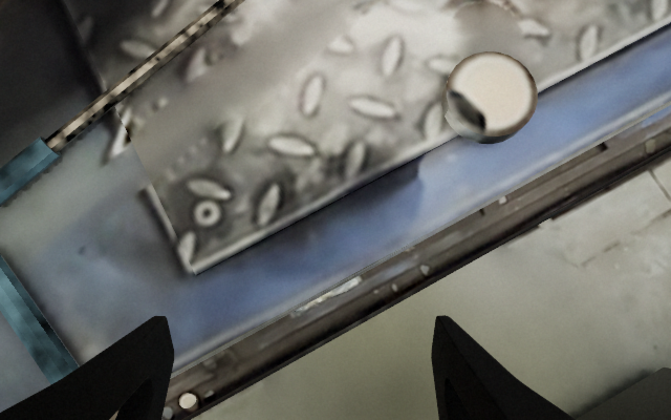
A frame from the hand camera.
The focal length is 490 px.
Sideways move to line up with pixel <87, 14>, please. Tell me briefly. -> 12.3 cm left, approximately.
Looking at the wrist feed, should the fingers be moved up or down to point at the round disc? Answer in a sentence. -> It's up.
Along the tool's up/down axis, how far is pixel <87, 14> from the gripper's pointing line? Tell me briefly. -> A correction of 5.0 cm up.
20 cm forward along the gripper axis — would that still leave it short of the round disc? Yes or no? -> No.
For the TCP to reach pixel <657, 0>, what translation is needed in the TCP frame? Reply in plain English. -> 17.8 cm right, 5.7 cm up and 18.6 cm forward in the hand's frame.
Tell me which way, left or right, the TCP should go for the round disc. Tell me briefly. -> Right.
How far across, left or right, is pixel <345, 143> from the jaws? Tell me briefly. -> 1.3 cm right, approximately.
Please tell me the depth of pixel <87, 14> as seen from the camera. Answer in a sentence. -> The camera is 25.9 cm from pixel <87, 14>.
